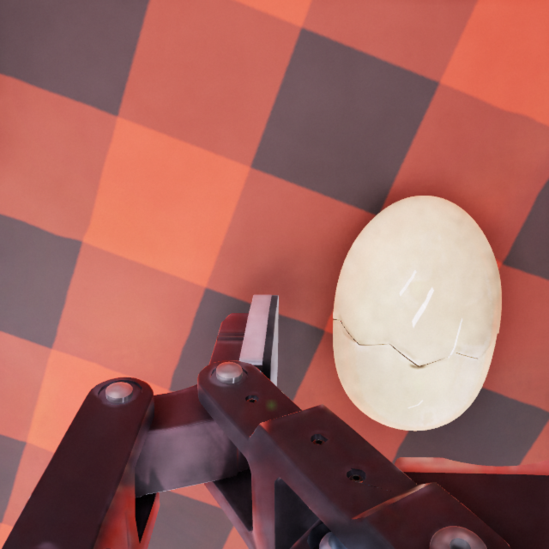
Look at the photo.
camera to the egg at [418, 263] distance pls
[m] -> 0.148 m
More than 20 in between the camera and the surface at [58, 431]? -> nope
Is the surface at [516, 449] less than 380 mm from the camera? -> yep
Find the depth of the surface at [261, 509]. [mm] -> 99 mm
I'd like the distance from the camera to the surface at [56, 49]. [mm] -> 172 mm
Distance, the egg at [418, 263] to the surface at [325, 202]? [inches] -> 1.8 in
